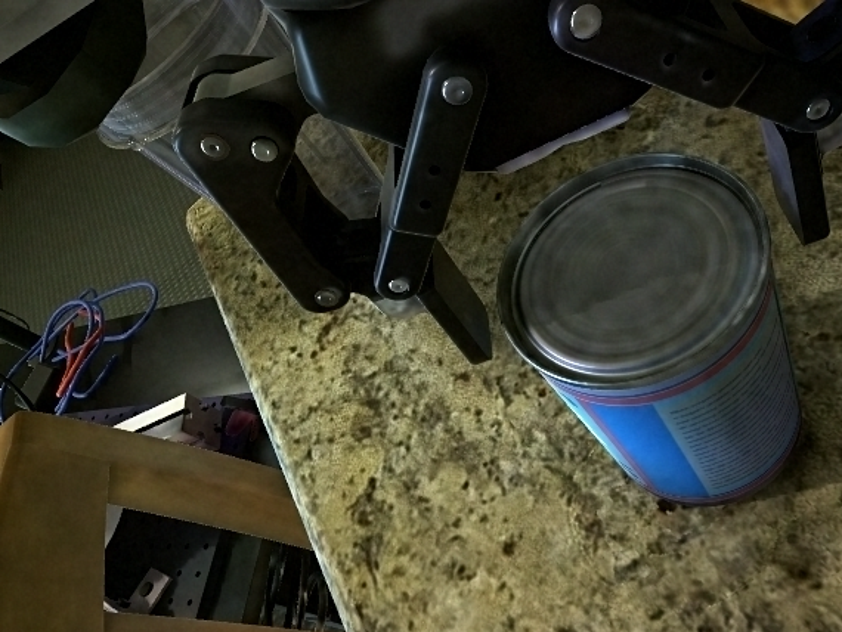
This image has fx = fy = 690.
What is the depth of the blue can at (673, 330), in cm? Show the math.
Actual size ~ 6.9 cm
Edges: (523, 357), (781, 311)
Size in pixels = sqrt((781 - 523)**2 + (357 - 311)**2) = 262 px
Distance from the camera = focal length * actual size / size in pixels = 690 * 6.9 / 262 = 18.2 cm
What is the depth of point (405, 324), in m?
0.372
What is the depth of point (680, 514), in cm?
26.1
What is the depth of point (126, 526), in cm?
72.3
